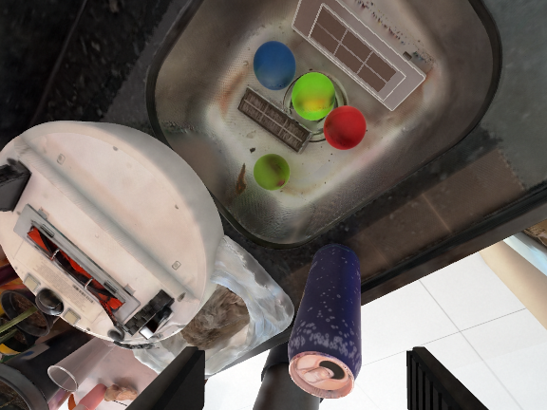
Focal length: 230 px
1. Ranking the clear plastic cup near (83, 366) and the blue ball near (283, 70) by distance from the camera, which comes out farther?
the clear plastic cup
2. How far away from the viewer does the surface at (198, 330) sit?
42.6 cm
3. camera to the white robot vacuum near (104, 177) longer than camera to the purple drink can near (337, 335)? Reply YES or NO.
YES
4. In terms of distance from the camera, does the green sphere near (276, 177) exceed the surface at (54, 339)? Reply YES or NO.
NO
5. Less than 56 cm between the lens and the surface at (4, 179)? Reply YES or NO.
YES
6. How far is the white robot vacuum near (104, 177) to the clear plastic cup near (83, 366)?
51.2 cm
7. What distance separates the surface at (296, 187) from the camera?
47.6 cm
